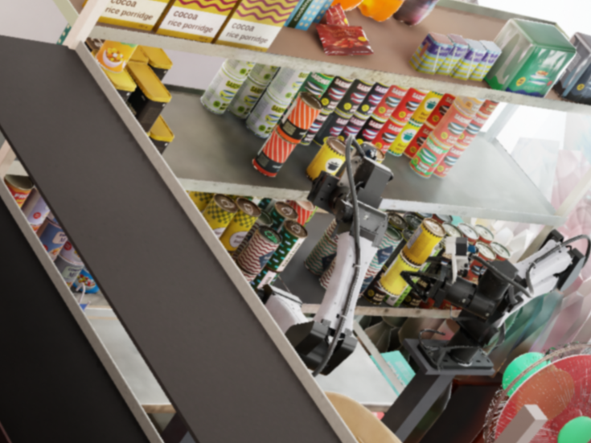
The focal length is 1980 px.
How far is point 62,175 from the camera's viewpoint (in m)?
2.83

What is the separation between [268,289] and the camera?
377.7cm

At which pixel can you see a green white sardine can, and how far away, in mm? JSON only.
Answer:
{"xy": [265, 125], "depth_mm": 3897}

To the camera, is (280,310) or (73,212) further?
(280,310)

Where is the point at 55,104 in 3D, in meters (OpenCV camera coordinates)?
(-0.360, -0.177, 2.984)

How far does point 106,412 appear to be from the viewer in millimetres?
2964

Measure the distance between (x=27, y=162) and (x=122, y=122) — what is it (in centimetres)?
27.7

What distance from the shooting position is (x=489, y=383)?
5.21 meters

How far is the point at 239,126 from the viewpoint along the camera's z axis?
390.0 cm

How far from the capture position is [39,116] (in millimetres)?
2928

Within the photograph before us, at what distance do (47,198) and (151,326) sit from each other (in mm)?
256

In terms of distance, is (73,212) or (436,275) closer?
(73,212)

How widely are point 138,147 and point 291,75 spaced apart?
0.87 metres

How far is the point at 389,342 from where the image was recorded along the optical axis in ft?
16.95

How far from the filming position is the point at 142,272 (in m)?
2.75

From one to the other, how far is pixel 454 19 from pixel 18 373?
5.136 feet

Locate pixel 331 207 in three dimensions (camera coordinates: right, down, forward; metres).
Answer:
(0.067, -0.027, 3.683)

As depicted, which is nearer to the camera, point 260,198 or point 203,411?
point 203,411
